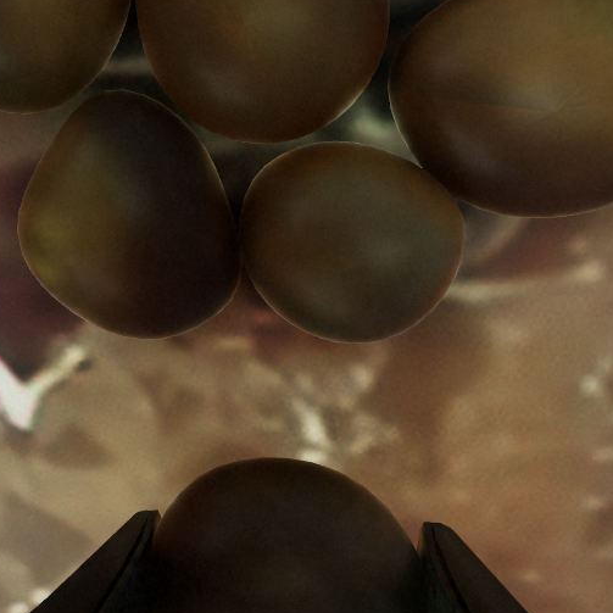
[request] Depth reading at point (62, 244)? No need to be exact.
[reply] around 10 cm
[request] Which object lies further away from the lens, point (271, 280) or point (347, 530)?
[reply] point (271, 280)
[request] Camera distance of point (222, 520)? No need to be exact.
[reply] around 8 cm
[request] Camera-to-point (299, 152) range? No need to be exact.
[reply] around 11 cm
